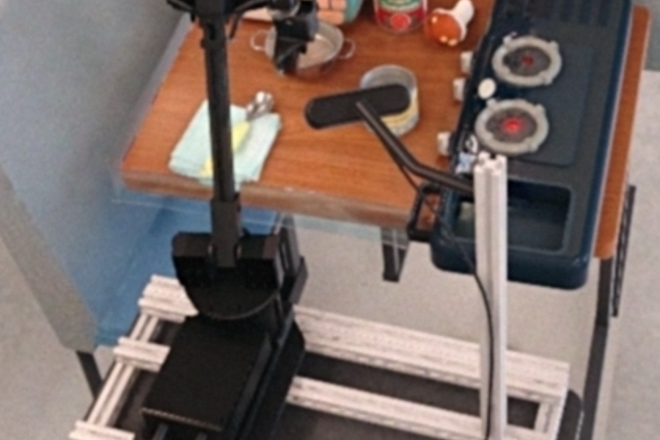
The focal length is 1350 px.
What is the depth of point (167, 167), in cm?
161.2
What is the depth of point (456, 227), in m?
1.486
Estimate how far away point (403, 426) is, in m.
1.340
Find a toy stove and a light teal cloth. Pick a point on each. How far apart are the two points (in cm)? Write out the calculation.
Toy stove: pixel (557, 74), depth ≈ 159.9 cm
Light teal cloth: pixel (245, 153), depth ≈ 160.6 cm
Offset across the image ≈ 38.0 cm
Depth offset = 160.6 - 159.9 = 0.7 cm
Straight-line distance = √(offset across the image² + depth offset²) = √(38.0² + 0.7²) = 38.0 cm
